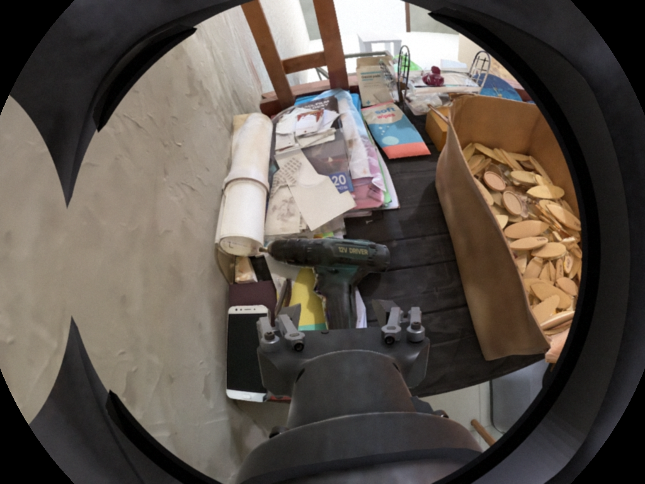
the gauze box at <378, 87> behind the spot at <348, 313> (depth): 0.23 metres
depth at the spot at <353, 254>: 0.35 metres
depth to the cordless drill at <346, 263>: 0.35 metres
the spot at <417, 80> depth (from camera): 0.49 metres
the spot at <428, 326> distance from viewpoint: 0.33 metres
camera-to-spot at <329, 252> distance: 0.35 metres
